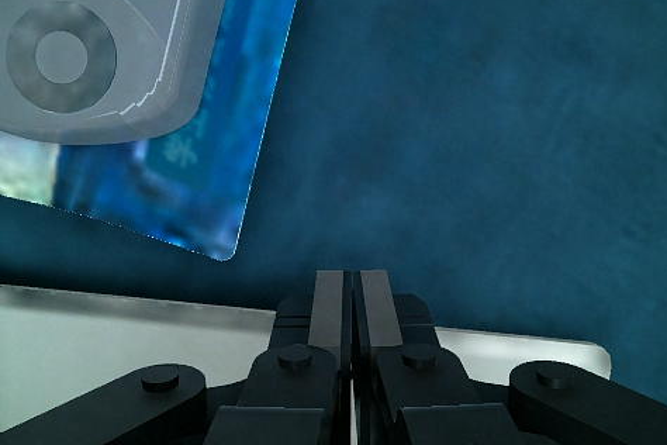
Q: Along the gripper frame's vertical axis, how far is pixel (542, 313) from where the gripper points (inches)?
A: 0.5 down
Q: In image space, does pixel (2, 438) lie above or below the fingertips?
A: below
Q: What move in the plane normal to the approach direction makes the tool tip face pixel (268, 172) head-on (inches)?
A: 0.8 to the left, 0.8 up
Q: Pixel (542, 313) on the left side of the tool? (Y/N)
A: N
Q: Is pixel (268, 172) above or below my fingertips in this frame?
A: above
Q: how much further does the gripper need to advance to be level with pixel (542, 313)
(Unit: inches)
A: 1.4
